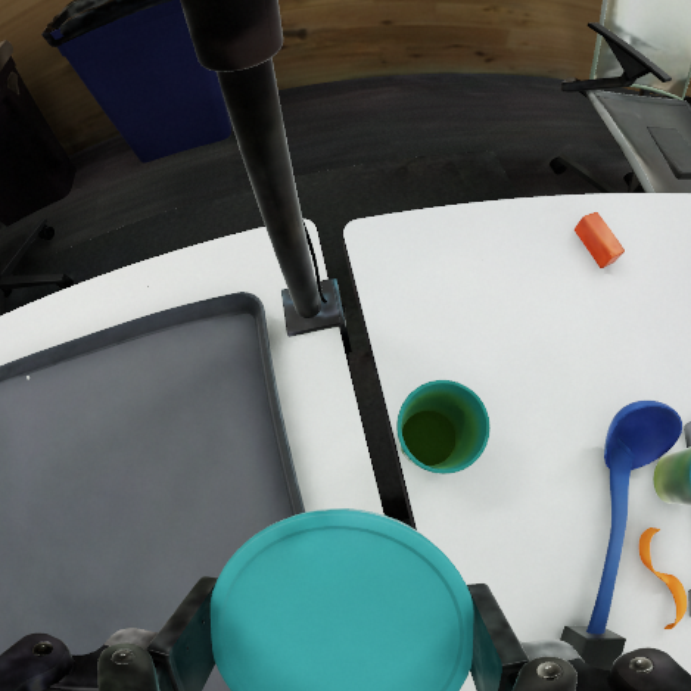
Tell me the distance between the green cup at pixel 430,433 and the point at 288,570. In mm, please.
266 mm
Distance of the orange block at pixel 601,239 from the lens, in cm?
38 cm
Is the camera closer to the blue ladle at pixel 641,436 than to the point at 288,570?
no
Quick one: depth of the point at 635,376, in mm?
352 mm
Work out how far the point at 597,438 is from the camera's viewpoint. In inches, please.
13 in
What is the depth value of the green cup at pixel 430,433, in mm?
342 mm
